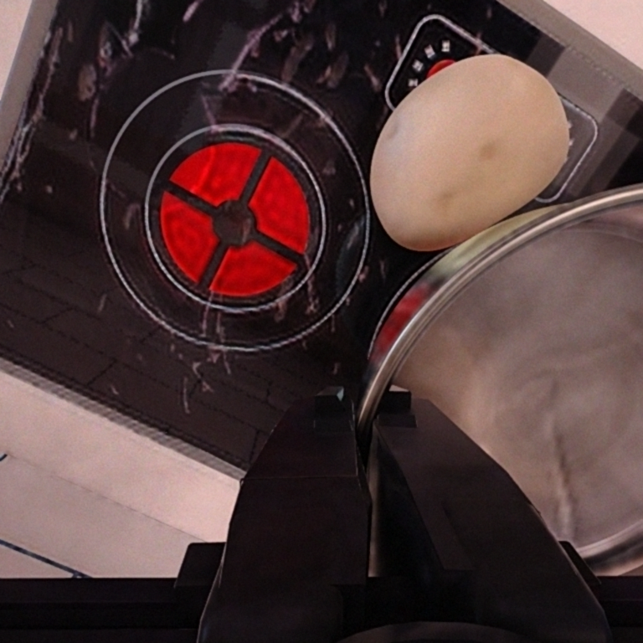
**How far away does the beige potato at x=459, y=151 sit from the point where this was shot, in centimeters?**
11.2

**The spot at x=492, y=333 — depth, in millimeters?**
99

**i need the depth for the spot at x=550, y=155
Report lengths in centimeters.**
11.6

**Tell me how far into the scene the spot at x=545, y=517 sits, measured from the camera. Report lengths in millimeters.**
113

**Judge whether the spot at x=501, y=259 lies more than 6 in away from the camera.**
no

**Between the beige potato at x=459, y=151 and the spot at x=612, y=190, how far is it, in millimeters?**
54

